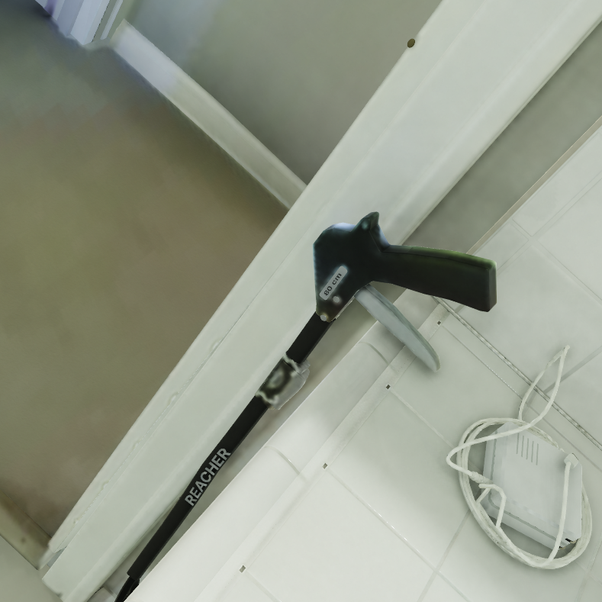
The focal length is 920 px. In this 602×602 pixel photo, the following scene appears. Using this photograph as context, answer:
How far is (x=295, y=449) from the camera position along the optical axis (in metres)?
0.672

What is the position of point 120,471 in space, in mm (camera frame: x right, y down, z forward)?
(-256, 241, 1309)

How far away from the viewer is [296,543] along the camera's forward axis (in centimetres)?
62.5

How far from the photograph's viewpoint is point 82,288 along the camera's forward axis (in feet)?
6.062

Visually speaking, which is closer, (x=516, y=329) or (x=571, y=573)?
(x=571, y=573)

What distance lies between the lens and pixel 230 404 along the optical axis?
1.049 m

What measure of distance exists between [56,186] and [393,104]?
4.269 feet

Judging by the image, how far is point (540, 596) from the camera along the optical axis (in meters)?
0.705

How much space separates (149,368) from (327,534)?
121.3 cm

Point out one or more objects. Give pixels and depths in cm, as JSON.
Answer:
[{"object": "white cable", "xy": [513, 552], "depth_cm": 70.9}]

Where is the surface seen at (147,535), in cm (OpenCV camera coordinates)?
(-21.6, 33.0, 130.3)

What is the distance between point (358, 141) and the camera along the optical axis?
0.859 meters

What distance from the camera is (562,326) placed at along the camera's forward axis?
81.0 centimetres

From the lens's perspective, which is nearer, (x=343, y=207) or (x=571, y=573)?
(x=571, y=573)

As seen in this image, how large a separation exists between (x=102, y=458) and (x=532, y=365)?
3.294 feet

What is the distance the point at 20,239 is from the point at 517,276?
4.200ft

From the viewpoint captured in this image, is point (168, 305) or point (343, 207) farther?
point (168, 305)

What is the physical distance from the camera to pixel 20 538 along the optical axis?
4.869 ft
